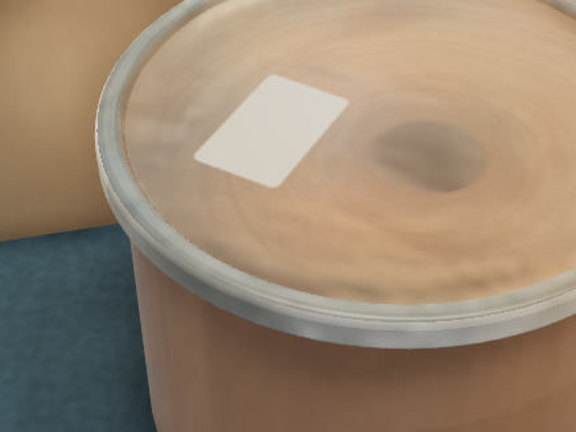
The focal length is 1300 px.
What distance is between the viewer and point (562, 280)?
0.160 meters

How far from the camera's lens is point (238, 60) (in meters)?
0.198

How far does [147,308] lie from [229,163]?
27 millimetres

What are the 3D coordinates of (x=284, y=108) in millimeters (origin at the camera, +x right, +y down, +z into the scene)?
(0, -15, 188)

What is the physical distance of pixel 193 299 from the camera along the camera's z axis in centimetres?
17.4

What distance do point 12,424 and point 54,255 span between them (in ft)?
0.132

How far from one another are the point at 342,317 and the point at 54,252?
0.106 meters

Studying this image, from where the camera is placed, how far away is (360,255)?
166 millimetres

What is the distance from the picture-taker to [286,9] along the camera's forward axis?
0.681 feet

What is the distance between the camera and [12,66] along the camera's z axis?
23.0 centimetres

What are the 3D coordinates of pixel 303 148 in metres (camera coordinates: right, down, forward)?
(0.002, -0.009, 0.182)

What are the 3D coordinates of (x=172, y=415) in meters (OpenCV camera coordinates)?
(-0.018, 0.030, 0.201)

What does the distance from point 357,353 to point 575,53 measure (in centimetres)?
6.5

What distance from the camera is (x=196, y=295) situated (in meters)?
0.173

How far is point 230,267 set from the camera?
16.3 cm

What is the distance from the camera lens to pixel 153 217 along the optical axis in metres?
0.170
